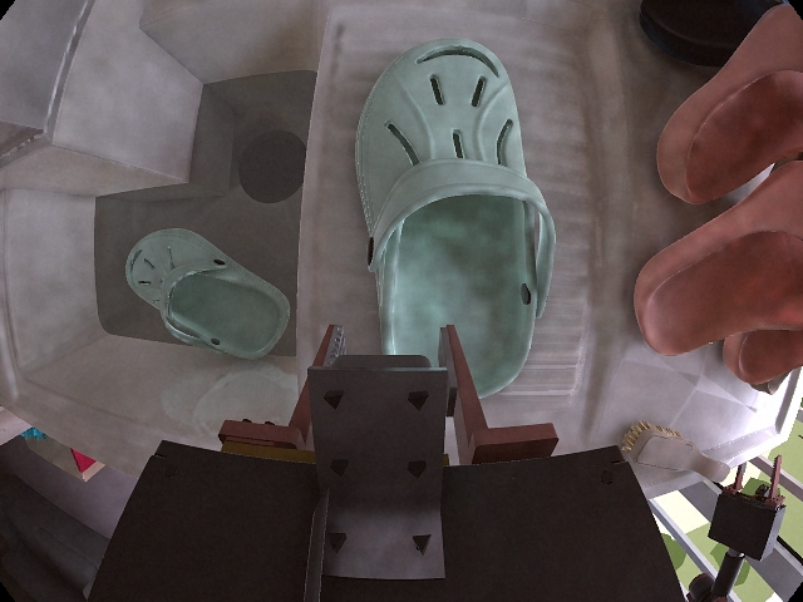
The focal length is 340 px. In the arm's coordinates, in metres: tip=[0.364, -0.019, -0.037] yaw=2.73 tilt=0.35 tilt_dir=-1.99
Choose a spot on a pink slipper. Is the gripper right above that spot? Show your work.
Pink slipper: pixel (747, 139)
Where the gripper would land: (393, 322)
Offset right in the image ≈ 0.276 m
Offset up in the image ≈ 0.149 m
Image right, in the arm's axes = (cos(yaw), sin(yaw)) = (cos(2.73), sin(2.73)) = (-0.916, 0.400)
Image up, in the arm's axes = (-sin(yaw), cos(yaw)) = (-0.400, -0.916)
Move = offset right × image right + offset up × image up = 0.276 × (-0.916, 0.400) + 0.149 × (-0.400, -0.916) = (-0.312, -0.026) m
Goal = tip + move = (0.364, -0.019) + (-0.312, -0.026) = (0.052, -0.045) m
Length of the move = √((-0.312)² + (-0.026)²) = 0.313 m
Lined up (within 0.02 m)? 0.313 ≥ 0.02, so no
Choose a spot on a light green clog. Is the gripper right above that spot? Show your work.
Light green clog: pixel (429, 151)
Where the gripper would land: (393, 322)
Offset right in the image ≈ 0.018 m
Offset up in the image ≈ 0.093 m
Image right, in the arm's axes = (cos(yaw), sin(yaw)) = (cos(2.73), sin(2.73)) = (-0.916, 0.400)
Image up, in the arm's axes = (-sin(yaw), cos(yaw)) = (-0.400, -0.916)
Move = offset right × image right + offset up × image up = 0.018 × (-0.916, 0.400) + 0.093 × (-0.400, -0.916) = (-0.054, -0.078) m
Goal = tip + move = (0.364, -0.019) + (-0.054, -0.078) = (0.310, -0.097) m
Length of the move = √((-0.054)² + (-0.078)²) = 0.095 m
Lined up (within 0.02 m)? 0.095 ≥ 0.02, so no
